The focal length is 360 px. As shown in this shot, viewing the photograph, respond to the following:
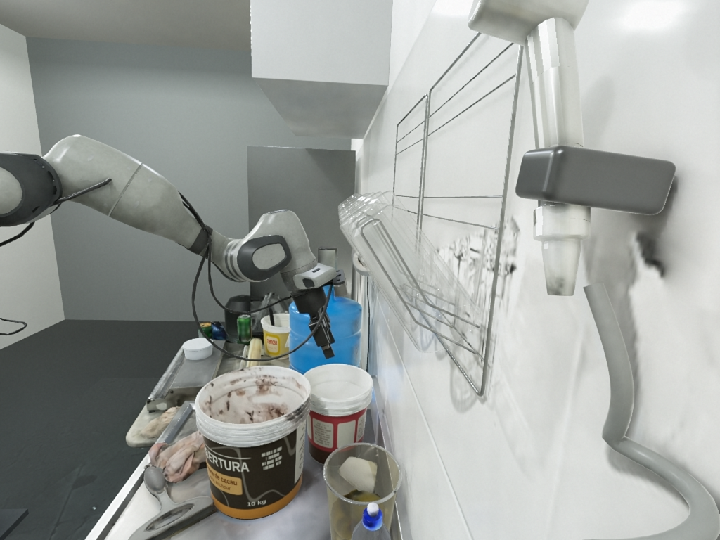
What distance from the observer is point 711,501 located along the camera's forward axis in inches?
4.79

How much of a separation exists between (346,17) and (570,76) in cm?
102.8

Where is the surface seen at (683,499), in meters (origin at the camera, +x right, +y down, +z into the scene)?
(0.126, 0.090, 0.141)

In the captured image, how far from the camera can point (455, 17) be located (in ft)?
1.435

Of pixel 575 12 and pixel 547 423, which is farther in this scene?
pixel 547 423

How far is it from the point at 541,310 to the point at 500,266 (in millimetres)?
68

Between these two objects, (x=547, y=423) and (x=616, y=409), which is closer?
(x=616, y=409)

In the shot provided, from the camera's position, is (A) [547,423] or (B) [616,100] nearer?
(B) [616,100]

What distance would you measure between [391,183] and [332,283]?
0.308m

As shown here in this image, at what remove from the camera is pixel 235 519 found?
72.3cm

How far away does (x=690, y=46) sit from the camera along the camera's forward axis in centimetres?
14.2

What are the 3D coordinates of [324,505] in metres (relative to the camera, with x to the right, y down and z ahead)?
(-0.075, 0.499, 0.762)

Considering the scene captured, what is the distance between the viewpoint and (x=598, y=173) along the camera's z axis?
141mm

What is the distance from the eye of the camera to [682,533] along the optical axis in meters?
0.112

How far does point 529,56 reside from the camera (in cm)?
16.2

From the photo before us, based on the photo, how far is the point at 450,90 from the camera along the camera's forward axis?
45.0cm

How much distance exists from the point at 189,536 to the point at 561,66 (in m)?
0.894
